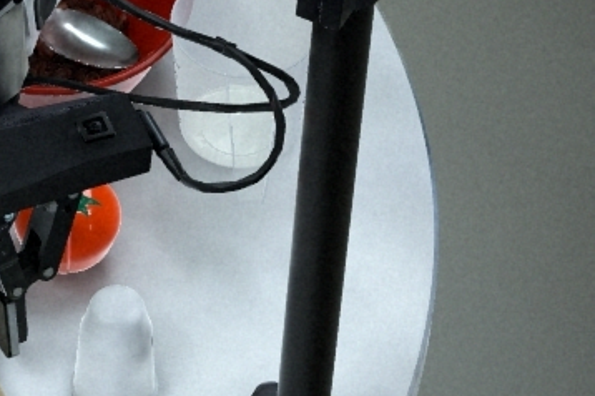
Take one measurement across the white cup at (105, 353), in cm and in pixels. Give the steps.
Real size ≈ 4.0 cm
Edges: (76, 353), (152, 353)
Size in pixels = 152 - 76 = 76 px
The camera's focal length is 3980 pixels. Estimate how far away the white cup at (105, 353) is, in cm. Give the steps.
Depth = focal length * real size / size in pixels = 3980 * 4.0 / 76 = 209.5 cm
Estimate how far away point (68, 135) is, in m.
1.935
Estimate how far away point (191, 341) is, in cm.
213.8
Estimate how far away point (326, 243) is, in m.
1.928
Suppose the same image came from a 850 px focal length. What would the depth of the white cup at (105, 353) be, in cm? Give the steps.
Depth = focal length * real size / size in pixels = 850 * 4.0 / 76 = 44.7 cm
